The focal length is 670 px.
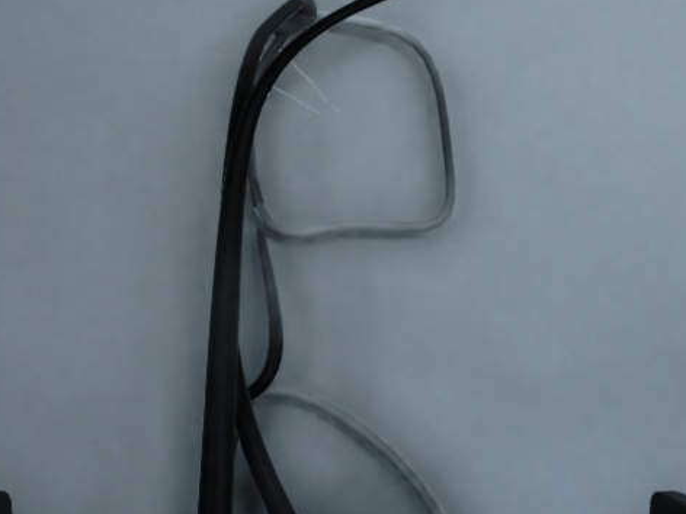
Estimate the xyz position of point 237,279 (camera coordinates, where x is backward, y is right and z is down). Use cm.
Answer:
(-11.1, -1.7, 0.3)

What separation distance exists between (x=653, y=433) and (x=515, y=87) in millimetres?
81

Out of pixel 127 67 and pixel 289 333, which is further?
pixel 127 67

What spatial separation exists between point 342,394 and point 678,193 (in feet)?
0.275

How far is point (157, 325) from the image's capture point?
13.4 centimetres

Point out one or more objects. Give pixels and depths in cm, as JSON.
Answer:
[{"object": "eyeglasses", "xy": [294, 485], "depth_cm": 11.9}]

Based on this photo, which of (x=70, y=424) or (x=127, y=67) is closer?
(x=70, y=424)

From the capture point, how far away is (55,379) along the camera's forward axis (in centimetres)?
13.1

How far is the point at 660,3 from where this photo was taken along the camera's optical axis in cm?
16.5

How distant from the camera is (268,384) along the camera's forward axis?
122 millimetres

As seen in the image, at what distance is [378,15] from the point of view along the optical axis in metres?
0.167

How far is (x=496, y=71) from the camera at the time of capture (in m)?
0.158

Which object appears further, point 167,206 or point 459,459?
point 167,206

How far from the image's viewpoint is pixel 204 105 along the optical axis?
6.18 inches

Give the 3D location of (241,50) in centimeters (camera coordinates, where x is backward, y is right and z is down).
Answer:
(-16.4, -2.5, -5.1)

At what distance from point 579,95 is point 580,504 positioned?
90 millimetres

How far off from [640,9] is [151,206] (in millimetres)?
130

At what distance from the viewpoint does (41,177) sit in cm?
15.0
